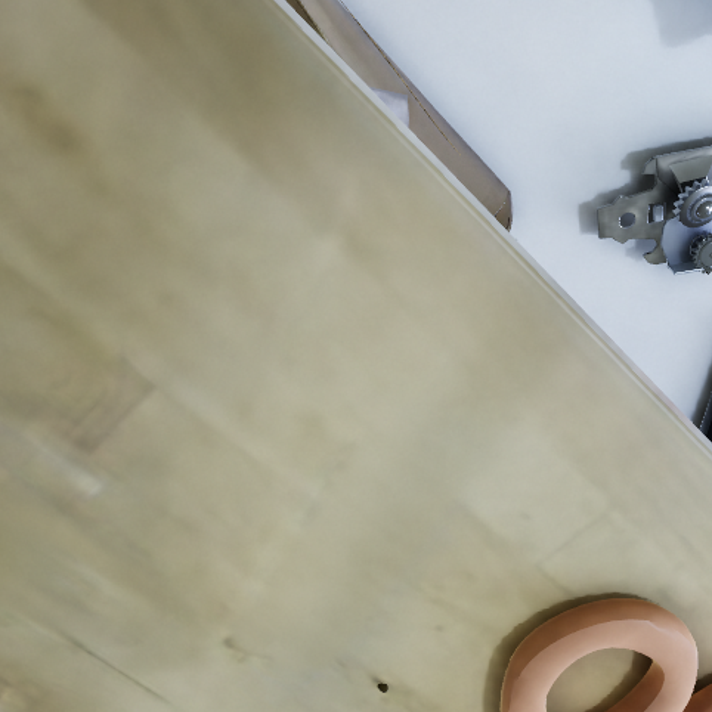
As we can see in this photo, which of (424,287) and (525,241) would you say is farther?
(525,241)

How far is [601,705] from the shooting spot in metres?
0.191

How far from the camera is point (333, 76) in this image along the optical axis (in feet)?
0.444

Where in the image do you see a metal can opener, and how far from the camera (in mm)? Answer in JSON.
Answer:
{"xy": [703, 238], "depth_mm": 318}

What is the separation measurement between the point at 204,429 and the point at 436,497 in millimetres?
52

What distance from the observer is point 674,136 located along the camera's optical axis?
322 millimetres

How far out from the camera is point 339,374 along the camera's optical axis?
0.514 feet

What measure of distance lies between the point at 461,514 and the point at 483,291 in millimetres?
51

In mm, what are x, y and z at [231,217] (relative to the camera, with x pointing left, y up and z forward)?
(23, 25, 145)

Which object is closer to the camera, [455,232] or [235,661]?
[455,232]

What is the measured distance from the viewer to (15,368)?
0.157m

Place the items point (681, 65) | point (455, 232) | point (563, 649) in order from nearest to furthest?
point (455, 232) < point (563, 649) < point (681, 65)

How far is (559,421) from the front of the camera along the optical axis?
0.160 m

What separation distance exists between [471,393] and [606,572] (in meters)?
0.057

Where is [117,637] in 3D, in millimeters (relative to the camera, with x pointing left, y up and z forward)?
(57, -68, 184)

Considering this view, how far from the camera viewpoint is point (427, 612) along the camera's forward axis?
180mm

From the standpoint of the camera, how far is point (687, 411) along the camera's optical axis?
370mm

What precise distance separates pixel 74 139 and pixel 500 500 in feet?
0.360
